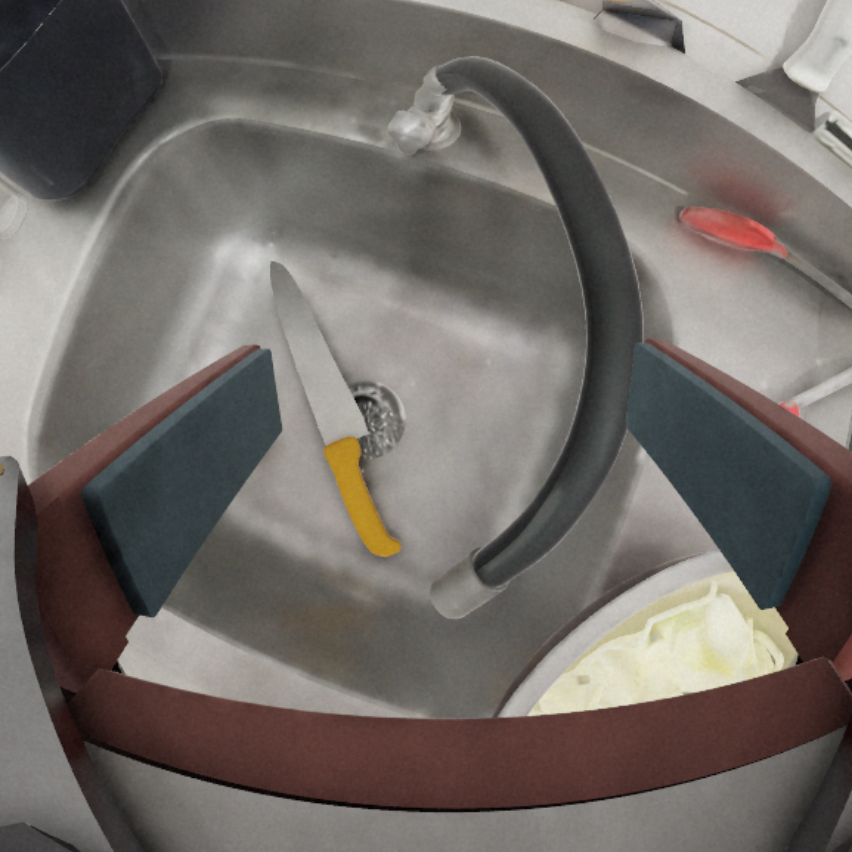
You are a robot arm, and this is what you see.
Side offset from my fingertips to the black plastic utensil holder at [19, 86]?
left by 322 mm
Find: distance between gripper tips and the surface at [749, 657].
328 mm
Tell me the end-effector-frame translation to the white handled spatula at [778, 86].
right by 236 mm; up by 168 mm; forward by 185 mm
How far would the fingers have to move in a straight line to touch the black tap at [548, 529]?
112 mm
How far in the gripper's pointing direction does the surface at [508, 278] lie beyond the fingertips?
412 mm
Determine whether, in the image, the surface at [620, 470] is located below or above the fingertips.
below
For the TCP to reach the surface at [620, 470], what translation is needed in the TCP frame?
right by 145 mm; down by 147 mm; forward by 216 mm
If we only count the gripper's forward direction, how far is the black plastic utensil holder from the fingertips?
162 mm
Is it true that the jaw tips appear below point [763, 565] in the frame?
no
